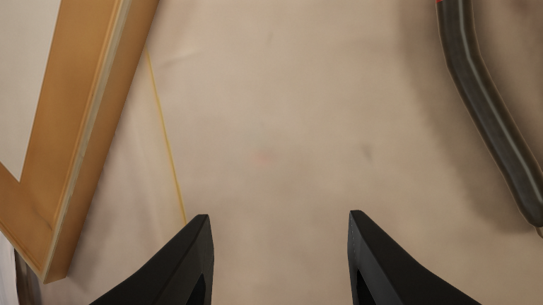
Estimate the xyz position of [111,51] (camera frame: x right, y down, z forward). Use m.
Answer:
(-0.078, -0.049, 0.226)

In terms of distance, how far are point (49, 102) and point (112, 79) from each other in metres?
0.055

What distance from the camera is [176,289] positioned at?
0.083 m

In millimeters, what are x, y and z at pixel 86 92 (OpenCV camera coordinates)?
(-98, -32, 245)

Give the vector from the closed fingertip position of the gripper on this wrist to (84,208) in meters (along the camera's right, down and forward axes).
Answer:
(-0.116, 0.014, 0.163)

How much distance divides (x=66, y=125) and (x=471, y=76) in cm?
21.1

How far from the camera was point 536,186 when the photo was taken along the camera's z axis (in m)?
0.140

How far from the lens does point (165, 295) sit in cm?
7.7

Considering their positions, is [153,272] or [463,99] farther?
[463,99]

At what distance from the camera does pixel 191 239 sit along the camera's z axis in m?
0.097

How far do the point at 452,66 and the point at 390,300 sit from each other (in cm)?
9.6

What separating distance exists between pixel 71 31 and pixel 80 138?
0.056 m

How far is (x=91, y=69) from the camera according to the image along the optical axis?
24.0 centimetres

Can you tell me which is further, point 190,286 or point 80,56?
point 80,56

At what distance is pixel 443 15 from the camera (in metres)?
0.146

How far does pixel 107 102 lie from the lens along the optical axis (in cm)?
24.2

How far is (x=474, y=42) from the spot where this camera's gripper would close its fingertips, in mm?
87

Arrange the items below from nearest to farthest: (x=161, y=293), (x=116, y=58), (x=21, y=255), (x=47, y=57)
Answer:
(x=161, y=293)
(x=116, y=58)
(x=47, y=57)
(x=21, y=255)

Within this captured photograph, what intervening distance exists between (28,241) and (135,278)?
26.4 cm

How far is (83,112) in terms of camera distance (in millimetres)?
249

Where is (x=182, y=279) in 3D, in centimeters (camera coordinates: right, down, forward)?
(-1.7, 2.4, 8.7)

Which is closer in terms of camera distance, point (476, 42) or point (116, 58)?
point (476, 42)

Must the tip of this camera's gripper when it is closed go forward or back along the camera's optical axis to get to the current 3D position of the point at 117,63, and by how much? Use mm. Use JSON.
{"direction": "forward", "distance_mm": 113}

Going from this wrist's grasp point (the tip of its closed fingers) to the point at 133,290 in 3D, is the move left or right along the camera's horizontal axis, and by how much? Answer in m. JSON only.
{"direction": "left", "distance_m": 0.025}

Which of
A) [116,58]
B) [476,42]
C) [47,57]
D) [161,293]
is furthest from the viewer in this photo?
[47,57]

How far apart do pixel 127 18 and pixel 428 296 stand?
194 millimetres

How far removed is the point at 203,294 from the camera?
0.347ft
